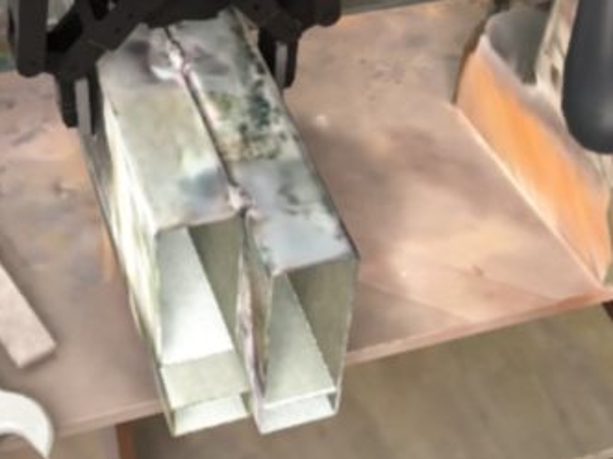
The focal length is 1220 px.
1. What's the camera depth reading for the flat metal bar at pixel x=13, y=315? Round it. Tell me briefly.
Depth: 0.59 metres.
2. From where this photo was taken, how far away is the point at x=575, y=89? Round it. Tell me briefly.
0.39 metres from the camera.
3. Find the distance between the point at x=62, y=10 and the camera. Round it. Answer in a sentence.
I'd estimate 0.62 metres.
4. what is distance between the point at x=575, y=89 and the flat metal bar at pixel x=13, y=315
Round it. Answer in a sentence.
That's roughly 0.31 metres.
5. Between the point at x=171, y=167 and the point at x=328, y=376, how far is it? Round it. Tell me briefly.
Approximately 0.12 metres.
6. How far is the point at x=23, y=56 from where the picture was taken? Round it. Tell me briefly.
About 0.52 metres from the camera.
